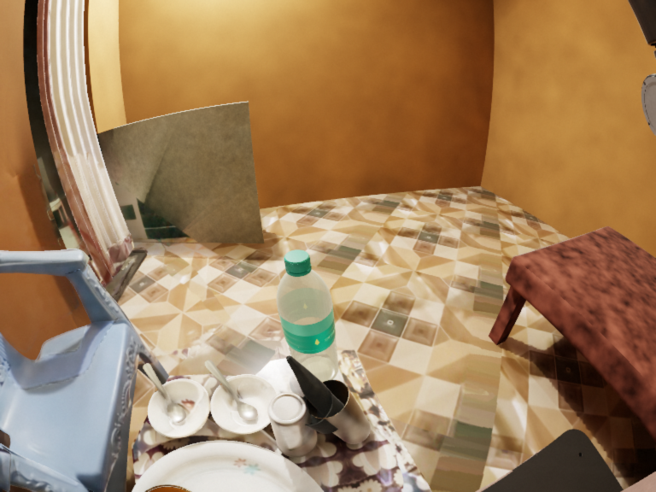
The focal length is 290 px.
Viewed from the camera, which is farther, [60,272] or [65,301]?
[65,301]

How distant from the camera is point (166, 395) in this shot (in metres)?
0.381

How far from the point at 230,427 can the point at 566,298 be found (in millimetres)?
894

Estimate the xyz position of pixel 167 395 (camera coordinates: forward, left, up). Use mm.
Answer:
(382, 270, -253)

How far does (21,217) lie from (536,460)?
1677 mm

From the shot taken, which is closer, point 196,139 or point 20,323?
point 20,323

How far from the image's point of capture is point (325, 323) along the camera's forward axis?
14.97 inches

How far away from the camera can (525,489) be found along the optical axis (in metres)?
0.334

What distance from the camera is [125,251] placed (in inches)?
53.92

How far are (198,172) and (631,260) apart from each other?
2274mm

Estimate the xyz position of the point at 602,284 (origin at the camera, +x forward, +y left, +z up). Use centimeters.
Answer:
(64.2, -93.2, -13.2)

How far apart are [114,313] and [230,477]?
50.8 centimetres

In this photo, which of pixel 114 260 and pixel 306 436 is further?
pixel 114 260

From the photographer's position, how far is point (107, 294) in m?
0.564

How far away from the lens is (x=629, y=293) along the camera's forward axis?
1.907ft

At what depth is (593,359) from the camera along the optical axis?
502 millimetres

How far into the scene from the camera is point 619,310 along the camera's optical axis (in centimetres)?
53.1
